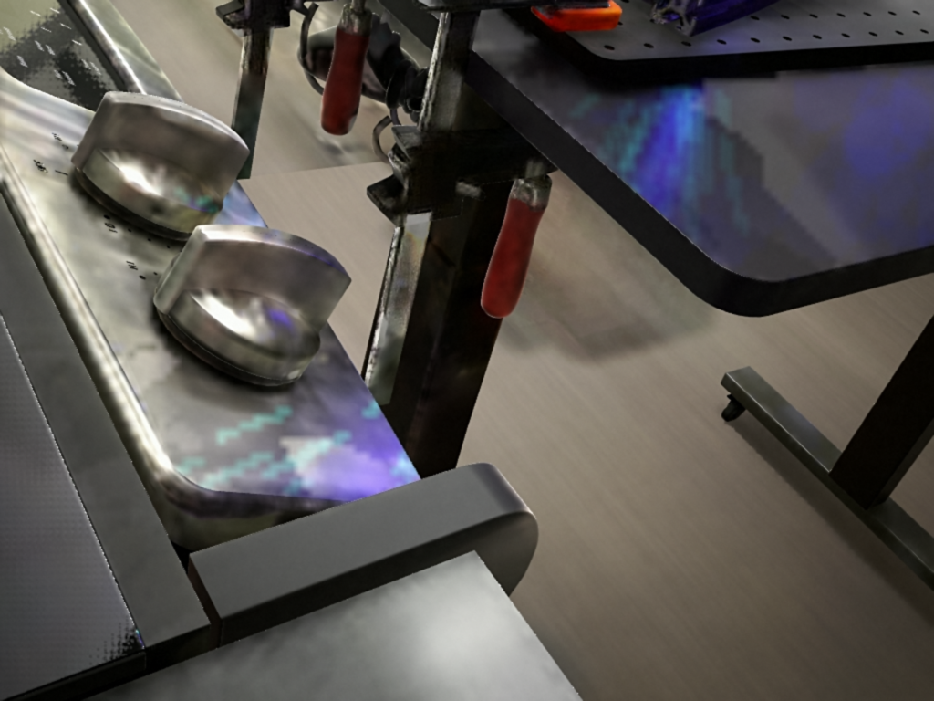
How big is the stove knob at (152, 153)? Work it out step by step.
Physical size ≈ 5.3 cm
Edge pixels: (91, 121), (227, 193)
Size in the image = √((227 − 91)² + (193 − 121)²) = 154 px
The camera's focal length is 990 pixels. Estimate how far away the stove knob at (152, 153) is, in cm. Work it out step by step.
Depth = focal length × physical size / size in the image = 990 × 5.3 / 154 = 34.1 cm
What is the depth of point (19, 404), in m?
0.24
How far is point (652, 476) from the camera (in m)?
1.65
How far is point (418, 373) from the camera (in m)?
0.72
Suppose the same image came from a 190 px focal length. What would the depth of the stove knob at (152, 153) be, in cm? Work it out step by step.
Depth = focal length × physical size / size in the image = 190 × 5.3 / 154 = 6.5 cm
